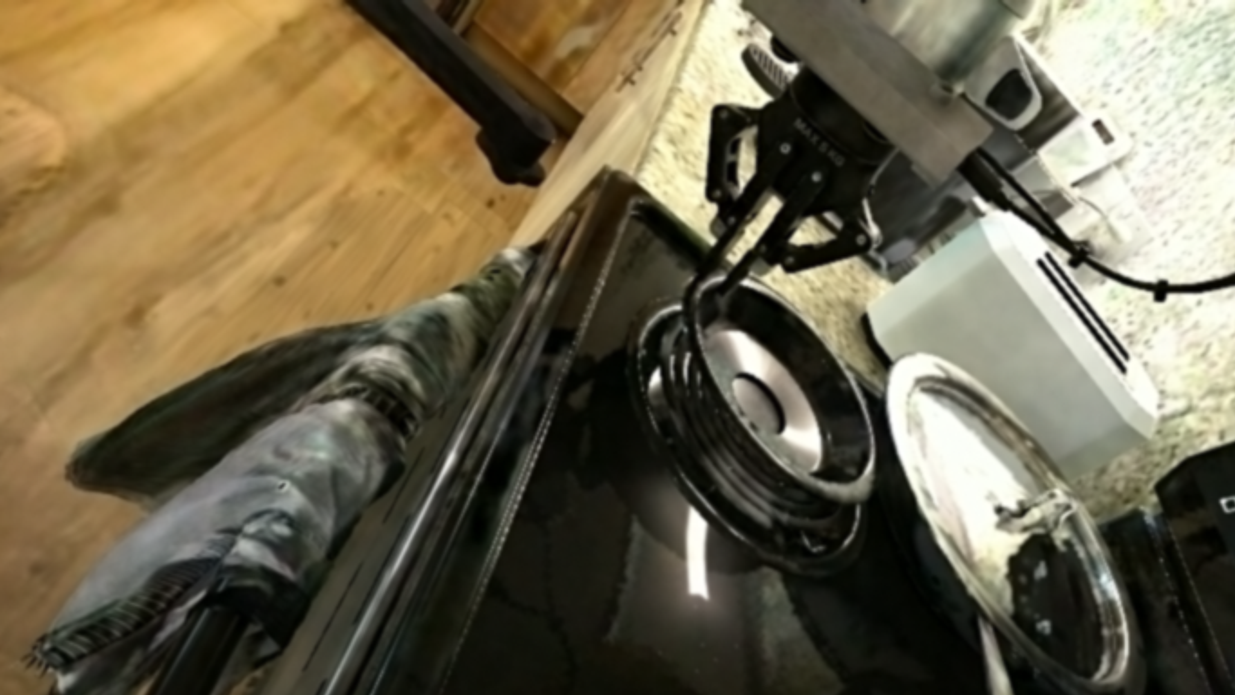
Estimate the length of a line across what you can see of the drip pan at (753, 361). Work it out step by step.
True size ≈ 18.3 cm
Edge pixels: (693, 277), (869, 497)
Size in pixels = sqrt((869 - 693)^2 + (497 - 277)^2) = 282 px
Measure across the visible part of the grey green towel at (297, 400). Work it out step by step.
True size ≈ 31.7 cm
Edge pixels: (75, 488), (500, 321)
Size in pixels = sqrt((500 - 75)^2 + (488 - 321)^2) = 457 px
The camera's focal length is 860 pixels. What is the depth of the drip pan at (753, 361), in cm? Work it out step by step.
Depth = focal length * true size / size in pixels = 860 * 18.3 / 282 = 55.8 cm
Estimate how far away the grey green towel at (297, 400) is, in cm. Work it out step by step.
Depth = focal length * true size / size in pixels = 860 * 31.7 / 457 = 59.7 cm
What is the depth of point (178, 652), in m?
0.349
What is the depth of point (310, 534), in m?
0.405
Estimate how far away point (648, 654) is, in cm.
43.0
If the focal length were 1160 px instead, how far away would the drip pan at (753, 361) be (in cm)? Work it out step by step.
Depth = focal length * true size / size in pixels = 1160 * 18.3 / 282 = 75.3 cm
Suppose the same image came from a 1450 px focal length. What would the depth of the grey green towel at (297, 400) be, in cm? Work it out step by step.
Depth = focal length * true size / size in pixels = 1450 * 31.7 / 457 = 100.6 cm
